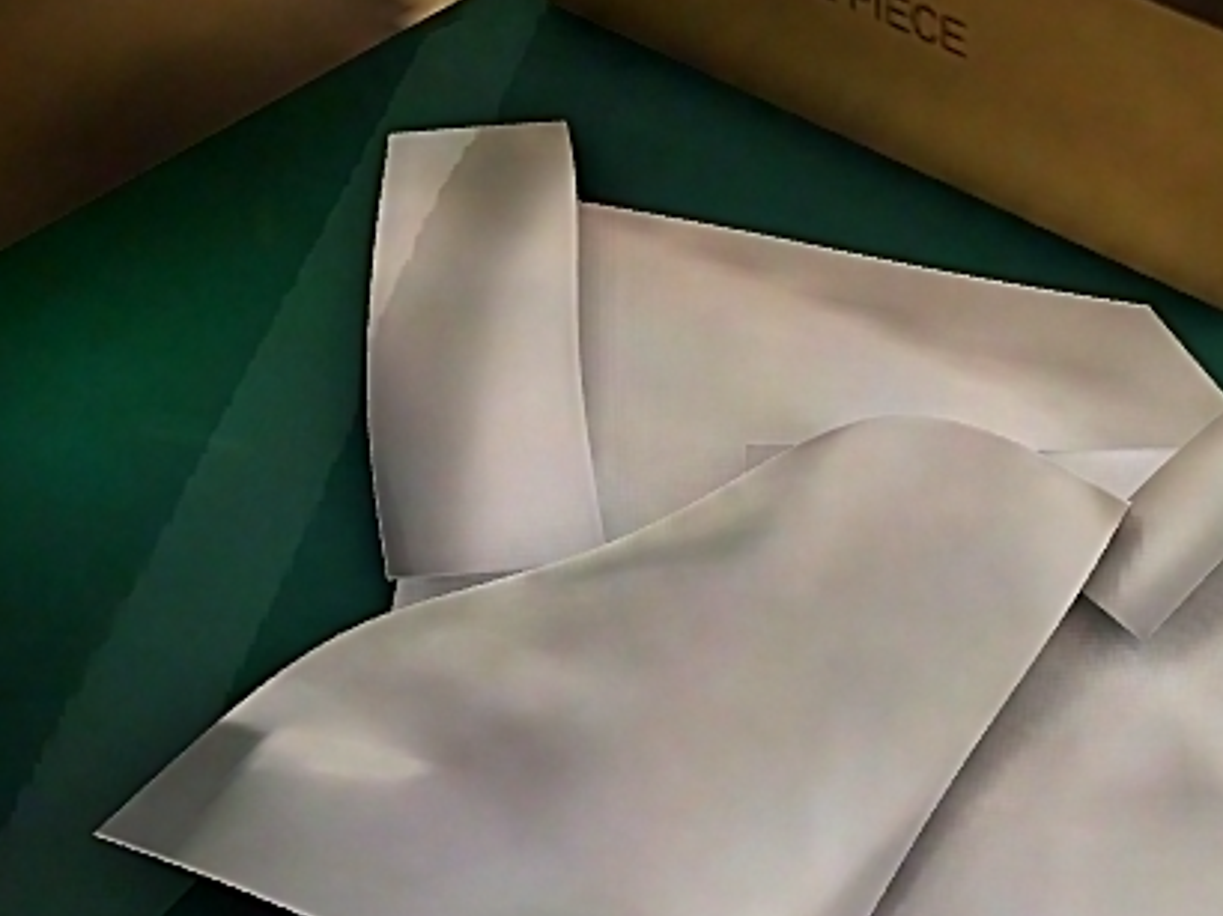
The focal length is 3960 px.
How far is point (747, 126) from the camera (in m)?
0.778
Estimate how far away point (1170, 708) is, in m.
0.624
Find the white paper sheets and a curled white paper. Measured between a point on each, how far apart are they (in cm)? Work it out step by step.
White paper sheets: at (711, 813), depth ≈ 60.4 cm
Curled white paper: at (493, 458), depth ≈ 69.2 cm
Offset in the image plane ≈ 6.3 cm
Depth offset = 69.2 - 60.4 = 8.8 cm
Total distance = sqrt(offset in the image plane^2 + depth offset^2) = sqrt(6.3^2 + 8.8^2) = 10.8 cm
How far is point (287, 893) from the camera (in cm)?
59.7
